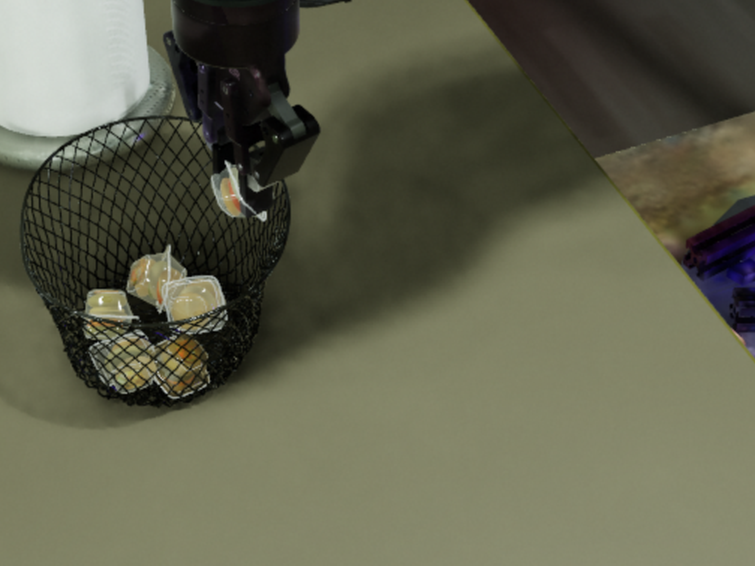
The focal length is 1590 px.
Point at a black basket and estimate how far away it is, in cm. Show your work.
Location: (265, 268)
Edges: (21, 218), (263, 293)
Apparent size = sqrt((263 - 21)**2 + (293 - 218)**2) = 253 px
Real size ~ 17.0 cm
Depth = focal length * real size / apparent size = 1590 * 17.0 / 253 = 106.8 cm
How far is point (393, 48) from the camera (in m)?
1.335
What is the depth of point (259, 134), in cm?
95.5
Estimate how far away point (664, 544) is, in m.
0.949
